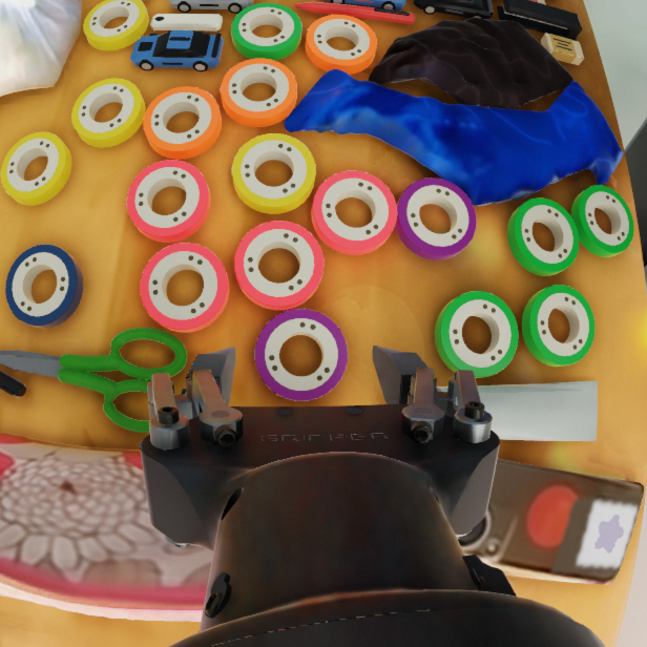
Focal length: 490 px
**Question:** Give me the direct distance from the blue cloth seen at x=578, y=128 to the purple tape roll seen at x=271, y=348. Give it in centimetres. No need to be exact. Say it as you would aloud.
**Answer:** Twenty-seven centimetres

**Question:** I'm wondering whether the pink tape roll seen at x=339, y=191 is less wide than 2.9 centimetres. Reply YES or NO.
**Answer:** NO

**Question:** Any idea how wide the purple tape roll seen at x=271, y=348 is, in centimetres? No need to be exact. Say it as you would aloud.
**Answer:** Five centimetres

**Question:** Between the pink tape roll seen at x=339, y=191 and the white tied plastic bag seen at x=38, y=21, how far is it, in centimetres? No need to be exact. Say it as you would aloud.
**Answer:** Twenty-six centimetres

